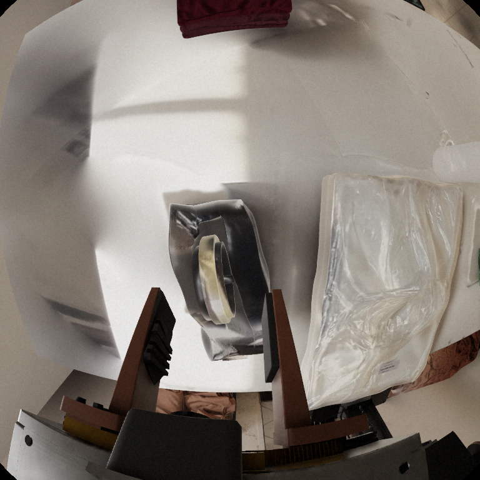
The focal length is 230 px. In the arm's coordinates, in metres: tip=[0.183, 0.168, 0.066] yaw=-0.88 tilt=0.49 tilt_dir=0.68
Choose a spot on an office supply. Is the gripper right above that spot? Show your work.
Office supply: at (214, 294)
Spot straight below the gripper: (229, 241)
Gap right in the image ≈ -0.008 m
Gap up in the image ≈ -0.022 m
Image right, in the arm's axes = (cos(yaw), sin(yaw)) = (cos(-0.88), sin(-0.88)) = (0.637, -0.771)
Image up, in the arm's axes = (-sin(yaw), cos(yaw)) = (0.771, 0.637)
Move = gap right × image right + gap up × image up = -0.008 × (0.637, -0.771) + (-0.022) × (0.771, 0.637) = (-0.022, -0.008) m
New position = tip + move = (0.183, 0.168) + (-0.022, -0.008) = (0.161, 0.160) m
Length of the move = √((-0.022)² + (-0.008)²) = 0.023 m
Lined up (within 0.02 m)? 0.023 ≥ 0.02, so no
